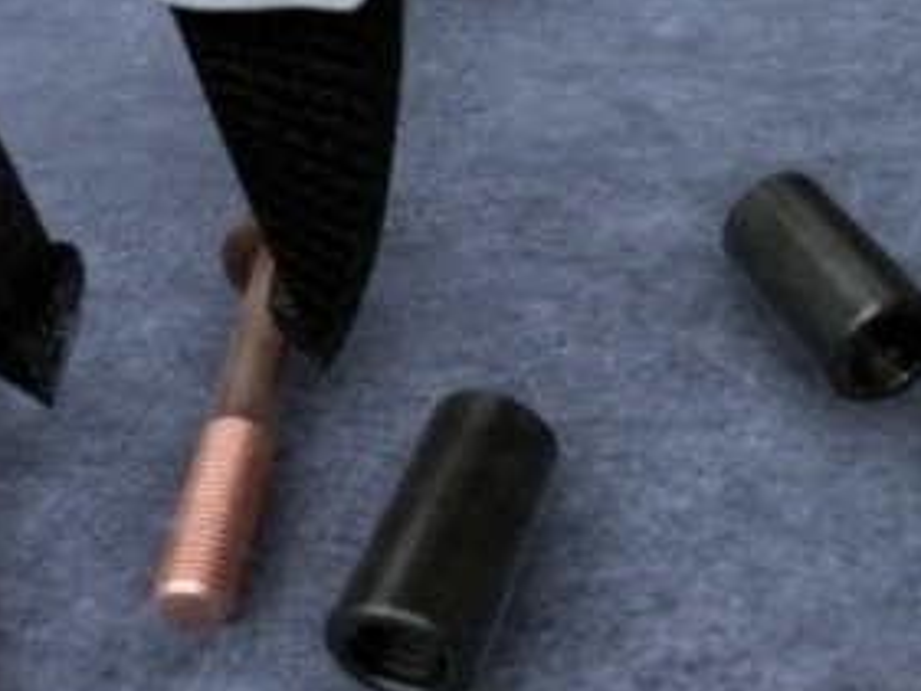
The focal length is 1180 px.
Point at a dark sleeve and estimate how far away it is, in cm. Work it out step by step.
Pixel: (427, 610)
Opposite edges: (380, 513), (513, 580)
Size in the image = √((513 - 380)² + (580 - 513)²) = 149 px
Physical size ≈ 1.7 cm
Distance = focal length · physical size / size in the image = 1180 · 1.7 / 149 = 13.5 cm
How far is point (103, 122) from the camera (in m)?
0.253
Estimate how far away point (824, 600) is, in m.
0.142
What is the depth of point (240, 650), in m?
0.145
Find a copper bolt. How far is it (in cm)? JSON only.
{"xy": [250, 384], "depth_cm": 16.3}
